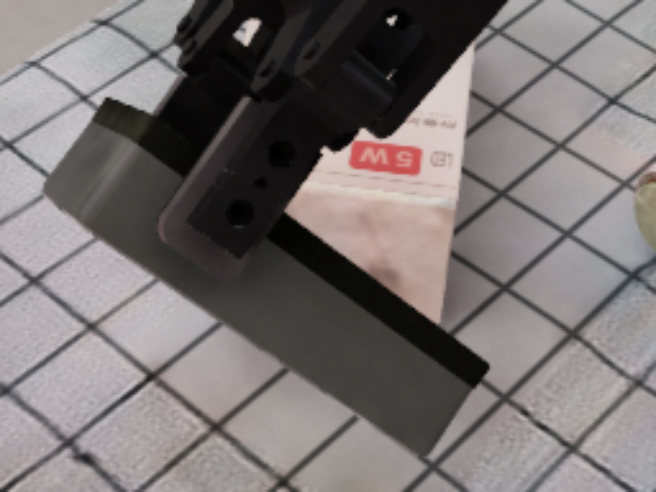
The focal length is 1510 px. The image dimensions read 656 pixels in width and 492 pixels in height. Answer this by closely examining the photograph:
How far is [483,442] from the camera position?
613 mm

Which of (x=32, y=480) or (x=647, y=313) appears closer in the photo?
(x=32, y=480)

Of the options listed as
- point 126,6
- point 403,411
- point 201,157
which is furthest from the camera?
point 126,6

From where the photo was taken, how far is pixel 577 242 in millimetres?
695

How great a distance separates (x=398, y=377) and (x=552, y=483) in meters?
0.248

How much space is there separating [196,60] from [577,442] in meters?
0.292

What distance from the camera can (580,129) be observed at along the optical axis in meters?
0.749

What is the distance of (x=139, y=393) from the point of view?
0.622 m

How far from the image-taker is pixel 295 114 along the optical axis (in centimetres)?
33.3

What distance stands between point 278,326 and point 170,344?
0.290 meters

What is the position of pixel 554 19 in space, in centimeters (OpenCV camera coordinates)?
(12.1, -12.1, 80.9)

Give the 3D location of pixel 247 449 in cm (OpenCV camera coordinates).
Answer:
(-3.3, 8.2, 60.5)

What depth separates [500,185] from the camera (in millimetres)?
718

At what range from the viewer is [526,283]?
0.675 metres

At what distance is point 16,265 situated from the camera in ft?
2.195

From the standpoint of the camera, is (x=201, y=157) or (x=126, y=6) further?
(x=126, y=6)

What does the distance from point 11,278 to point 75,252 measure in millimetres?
31
